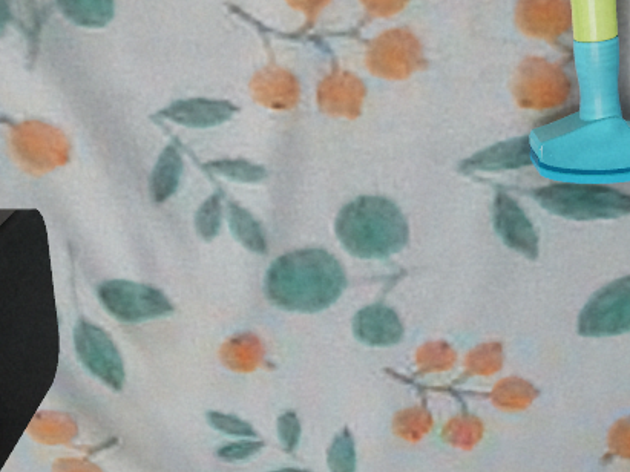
The direct distance between pixel x=288, y=259 and the toy water pump at x=583, y=155 works out to 14 cm.
The estimated depth of the toy water pump at x=583, y=155 from the camera is 38 cm.
The nearer to the camera, of pixel x=454, y=5 and pixel x=187, y=426, is pixel x=454, y=5.
From the lens, pixel x=259, y=206 is about 42 cm away.
The depth of pixel x=72, y=43 is 40 cm.
Taking depth into account, pixel x=259, y=206 and pixel x=454, y=5 are 12 cm apart.
The range from the camera to pixel x=479, y=86 is 40 cm.
